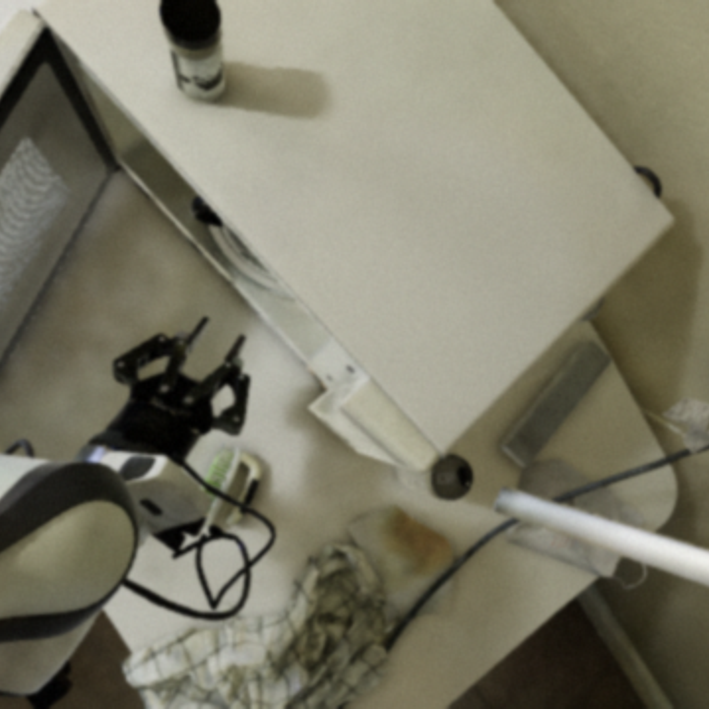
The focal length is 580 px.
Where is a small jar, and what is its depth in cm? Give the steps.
Location: (192, 81)
Edge pixels: (171, 69), (224, 65)
Size in pixels = sqrt((224 - 171)^2 + (69 - 65)^2) = 53 px
Actual size: about 4.1 cm
Distance from the camera = focal length * actual size / size in pixels = 580 * 4.1 / 53 = 44.9 cm
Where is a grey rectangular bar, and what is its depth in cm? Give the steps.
Location: (589, 371)
Edge pixels: (512, 458), (600, 347)
Size in pixels = sqrt((600 - 512)^2 + (458 - 347)^2) = 142 px
Actual size: about 22.1 cm
Distance from the camera = focal length * actual size / size in pixels = 580 * 22.1 / 142 = 90.3 cm
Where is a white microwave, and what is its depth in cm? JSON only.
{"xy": [487, 166], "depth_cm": 56.0}
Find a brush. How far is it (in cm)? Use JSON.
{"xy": [231, 455], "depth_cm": 75.1}
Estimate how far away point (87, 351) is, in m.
0.75
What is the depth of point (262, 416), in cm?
79.2
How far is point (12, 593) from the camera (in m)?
0.30
